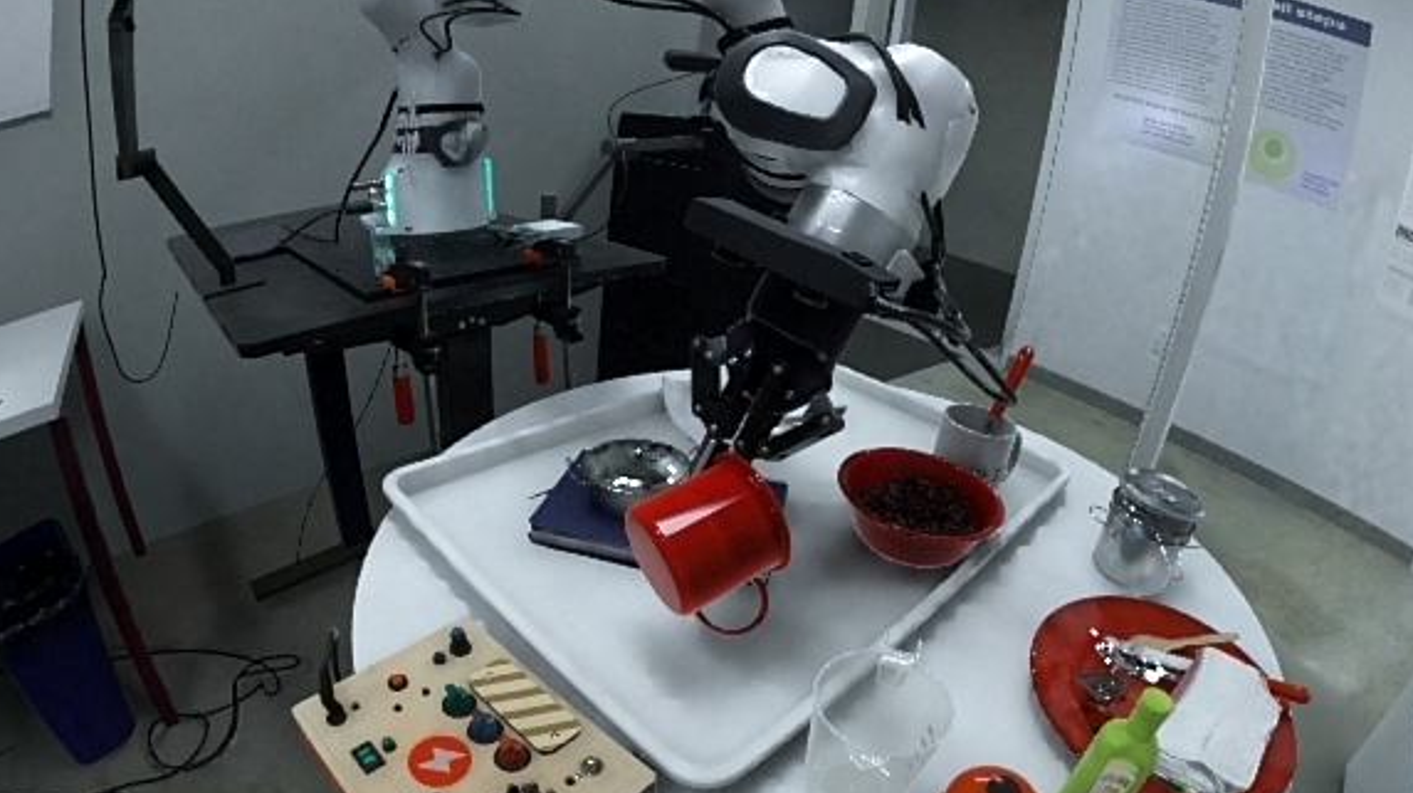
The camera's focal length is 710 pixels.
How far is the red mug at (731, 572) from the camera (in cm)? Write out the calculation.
Physical size ~ 10.9 cm
Edges: (678, 484), (761, 622)
Size in the image = sqrt((761 - 678)**2 + (622 - 484)**2) = 161 px
Depth = focal length * physical size / size in the image = 710 * 10.9 / 161 = 48.1 cm
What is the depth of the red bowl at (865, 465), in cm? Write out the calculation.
Physical size ~ 14.3 cm
Edges: (837, 482), (990, 533)
Size in the image = sqrt((990 - 837)**2 + (533 - 482)**2) = 161 px
Depth = focal length * physical size / size in the image = 710 * 14.3 / 161 = 63.1 cm
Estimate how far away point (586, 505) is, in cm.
62.8
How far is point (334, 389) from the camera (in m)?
1.390
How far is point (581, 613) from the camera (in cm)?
53.4
